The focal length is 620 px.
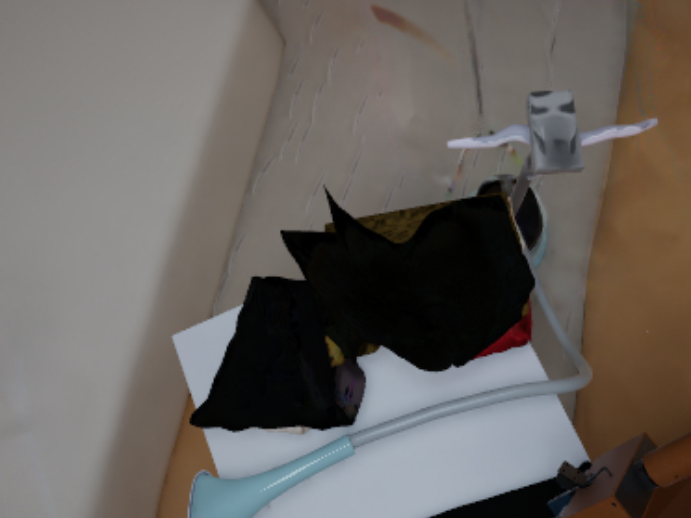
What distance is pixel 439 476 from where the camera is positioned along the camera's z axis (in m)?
1.101

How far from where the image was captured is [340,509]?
1.105m

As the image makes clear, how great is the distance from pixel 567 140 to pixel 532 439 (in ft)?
1.788

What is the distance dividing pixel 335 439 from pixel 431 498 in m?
0.192

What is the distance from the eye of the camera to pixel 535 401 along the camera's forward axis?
3.646ft

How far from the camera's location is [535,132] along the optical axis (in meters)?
1.147

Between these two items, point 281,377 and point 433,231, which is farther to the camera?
point 281,377

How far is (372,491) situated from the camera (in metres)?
1.106

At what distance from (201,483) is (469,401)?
483 mm

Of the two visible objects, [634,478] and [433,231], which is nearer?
[634,478]

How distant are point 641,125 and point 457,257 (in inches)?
20.10

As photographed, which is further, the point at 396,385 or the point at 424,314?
the point at 396,385

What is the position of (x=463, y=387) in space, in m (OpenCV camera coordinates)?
(0.213, 0.230, 1.128)

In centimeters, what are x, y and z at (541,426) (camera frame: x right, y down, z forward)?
(34.4, 29.3, 110.2)

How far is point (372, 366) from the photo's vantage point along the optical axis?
3.776 ft

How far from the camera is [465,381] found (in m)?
1.130

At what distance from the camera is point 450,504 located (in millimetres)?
1090
